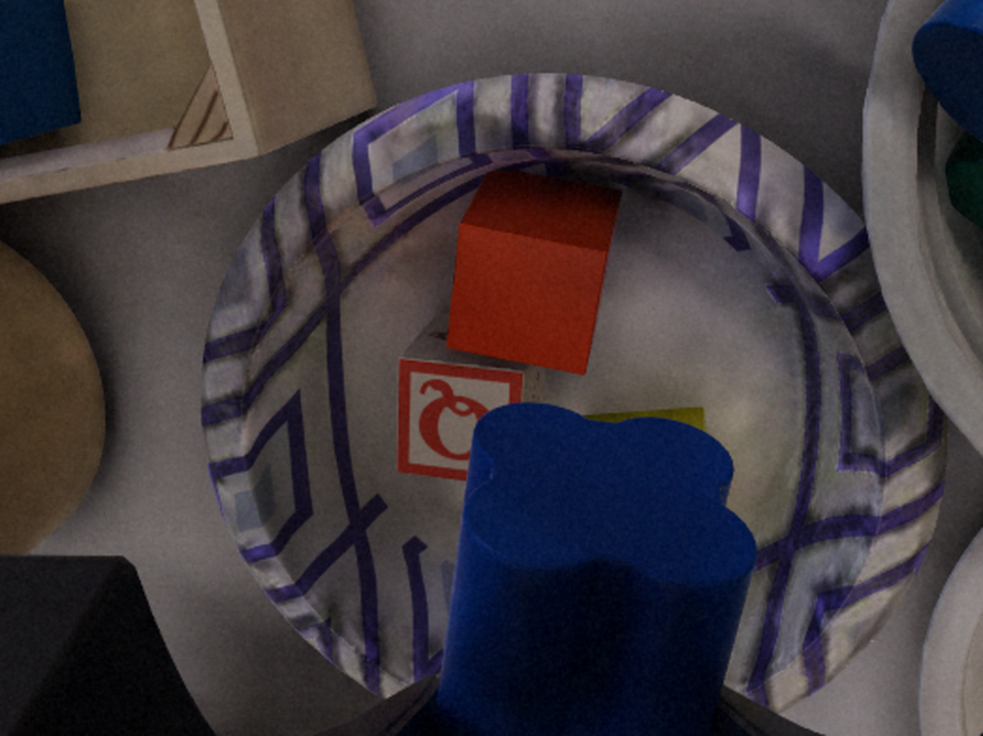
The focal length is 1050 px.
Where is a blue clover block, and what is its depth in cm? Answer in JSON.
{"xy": [561, 601], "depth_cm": 11.9}
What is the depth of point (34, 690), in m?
0.041
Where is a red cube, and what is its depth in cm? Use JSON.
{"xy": [555, 301], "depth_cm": 20.4}
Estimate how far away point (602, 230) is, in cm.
20.5
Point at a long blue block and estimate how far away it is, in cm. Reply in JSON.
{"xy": [21, 64], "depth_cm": 21.9}
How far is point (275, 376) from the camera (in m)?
0.222
